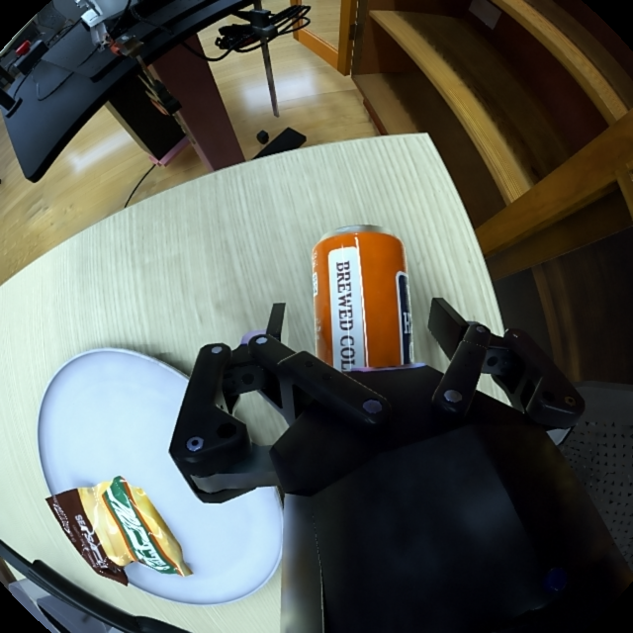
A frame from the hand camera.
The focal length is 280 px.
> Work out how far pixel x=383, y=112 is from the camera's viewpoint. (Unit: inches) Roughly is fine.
about 33 inches
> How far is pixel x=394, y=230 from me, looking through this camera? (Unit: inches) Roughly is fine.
about 8 inches
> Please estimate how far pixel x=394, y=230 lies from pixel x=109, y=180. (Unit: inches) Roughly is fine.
about 55 inches
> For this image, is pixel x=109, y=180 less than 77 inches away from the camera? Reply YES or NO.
YES
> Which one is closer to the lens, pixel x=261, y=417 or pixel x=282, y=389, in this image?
pixel x=282, y=389
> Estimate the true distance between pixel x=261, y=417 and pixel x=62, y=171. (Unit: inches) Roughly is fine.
about 72 inches
